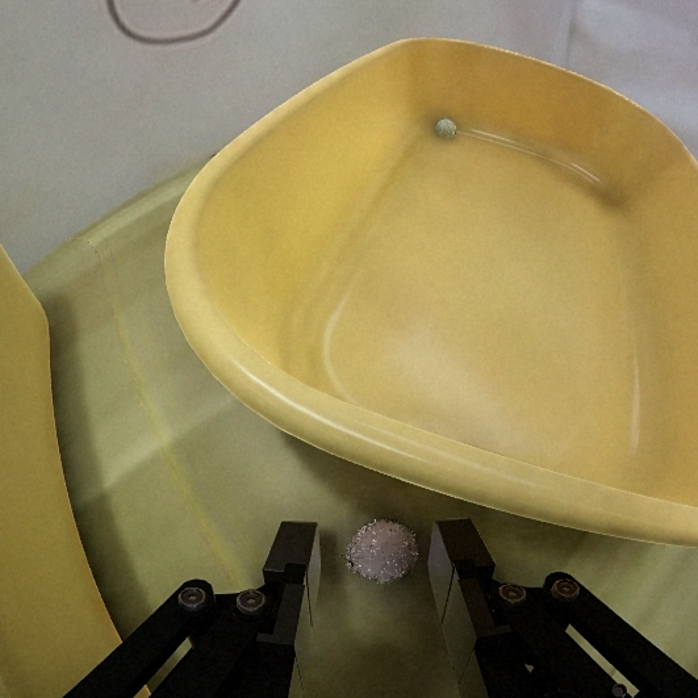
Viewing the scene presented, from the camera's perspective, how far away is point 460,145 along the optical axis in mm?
188

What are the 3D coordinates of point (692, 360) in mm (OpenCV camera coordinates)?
(123, 4, 82)

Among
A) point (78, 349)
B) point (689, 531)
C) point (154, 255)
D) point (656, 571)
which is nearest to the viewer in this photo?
point (689, 531)

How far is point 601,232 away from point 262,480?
20.0 centimetres

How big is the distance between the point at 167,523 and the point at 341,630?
2.40 inches

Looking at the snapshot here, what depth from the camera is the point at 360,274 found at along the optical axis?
0.132 meters

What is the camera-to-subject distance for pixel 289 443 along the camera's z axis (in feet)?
0.340

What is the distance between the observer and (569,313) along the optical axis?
0.400ft

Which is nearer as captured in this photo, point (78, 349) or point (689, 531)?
point (689, 531)

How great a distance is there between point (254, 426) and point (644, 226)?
0.679 ft

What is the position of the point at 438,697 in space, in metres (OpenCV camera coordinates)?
(0.024, 0.100, 0.062)

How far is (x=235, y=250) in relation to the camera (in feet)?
0.253

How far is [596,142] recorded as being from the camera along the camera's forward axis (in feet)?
0.526

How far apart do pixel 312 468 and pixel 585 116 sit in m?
0.252

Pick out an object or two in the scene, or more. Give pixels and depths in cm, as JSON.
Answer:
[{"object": "yellow bin", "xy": [318, 253], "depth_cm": 12.3}, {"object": "small pink pom pom", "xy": [373, 543], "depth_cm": 7.5}]

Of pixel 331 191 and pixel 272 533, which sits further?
pixel 331 191

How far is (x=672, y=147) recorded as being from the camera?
0.344 ft

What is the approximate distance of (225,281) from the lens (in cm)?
6.8
